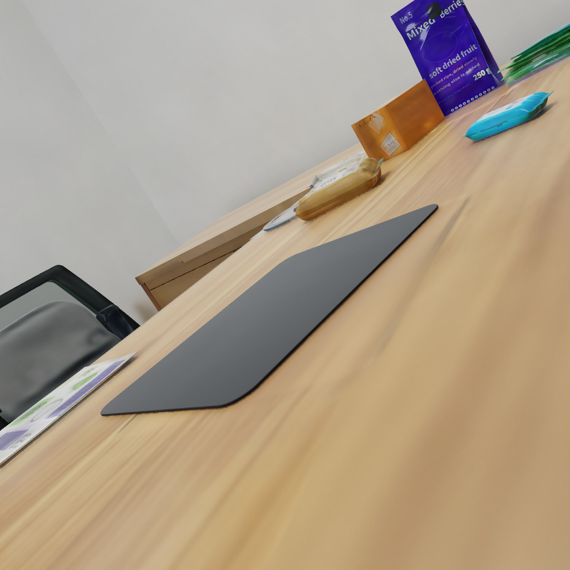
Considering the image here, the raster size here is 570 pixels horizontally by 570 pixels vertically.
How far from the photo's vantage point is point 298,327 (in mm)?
391

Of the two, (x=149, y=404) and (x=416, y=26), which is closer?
(x=149, y=404)

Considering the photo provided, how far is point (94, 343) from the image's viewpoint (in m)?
1.152

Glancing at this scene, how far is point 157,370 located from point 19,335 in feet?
2.236

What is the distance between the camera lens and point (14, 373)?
1035 millimetres

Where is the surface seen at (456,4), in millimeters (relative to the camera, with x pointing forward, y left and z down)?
(1000, -284, -465)

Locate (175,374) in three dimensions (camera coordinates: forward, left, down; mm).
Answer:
(459, 84, 68)

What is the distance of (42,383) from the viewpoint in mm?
1058

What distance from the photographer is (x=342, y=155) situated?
1.545m

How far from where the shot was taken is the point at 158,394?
0.432 meters

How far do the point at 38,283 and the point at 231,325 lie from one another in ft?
3.067

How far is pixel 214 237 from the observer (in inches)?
57.08

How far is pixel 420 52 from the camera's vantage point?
103.1 centimetres

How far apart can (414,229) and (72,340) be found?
846 mm

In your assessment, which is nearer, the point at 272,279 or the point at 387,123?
the point at 272,279

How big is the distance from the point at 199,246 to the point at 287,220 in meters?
0.615

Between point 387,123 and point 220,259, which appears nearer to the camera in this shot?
point 387,123
